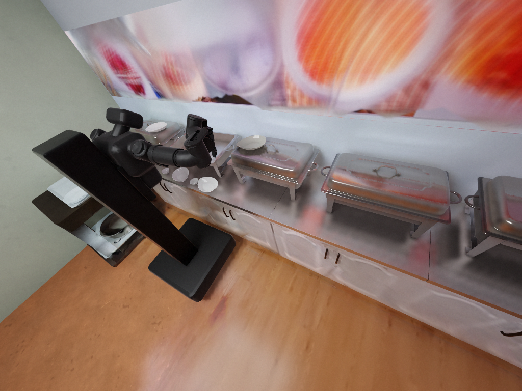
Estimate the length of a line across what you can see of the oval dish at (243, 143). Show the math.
Actual size ≈ 19.3 cm
Edges: (237, 142), (265, 142)
Apparent size = 265 − 237 = 28 px
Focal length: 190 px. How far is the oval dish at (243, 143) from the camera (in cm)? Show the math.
Distance from the camera = focal length × actual size ÷ apparent size = 190 × 19.3 ÷ 28 = 131.0 cm
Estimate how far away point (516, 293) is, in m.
0.738
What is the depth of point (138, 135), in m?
0.957
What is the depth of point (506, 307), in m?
0.717
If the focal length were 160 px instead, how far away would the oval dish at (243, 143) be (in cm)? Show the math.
Distance from the camera = focal length × actual size ÷ apparent size = 160 × 19.3 ÷ 28 = 110.3 cm
